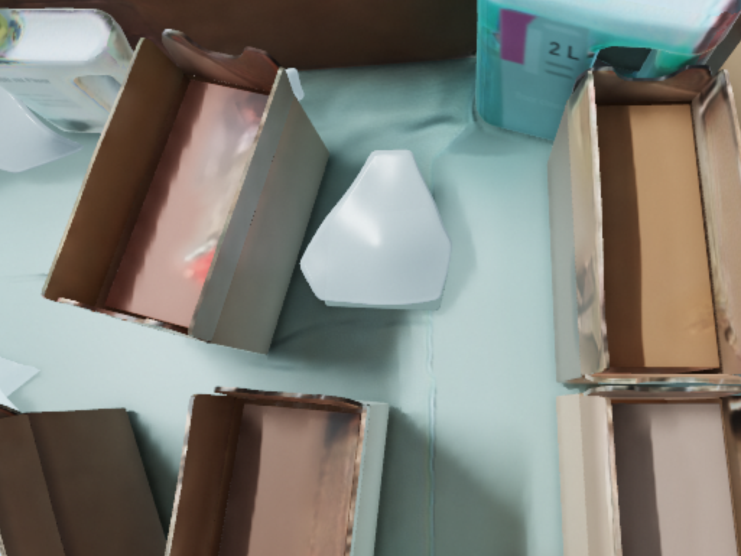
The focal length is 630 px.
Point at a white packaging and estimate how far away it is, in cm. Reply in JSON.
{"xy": [386, 221], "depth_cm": 57.4}
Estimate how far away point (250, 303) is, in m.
0.53
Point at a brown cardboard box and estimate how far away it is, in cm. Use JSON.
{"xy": [246, 246], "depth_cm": 49.6}
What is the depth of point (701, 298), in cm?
45.4
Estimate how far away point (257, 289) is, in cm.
54.2
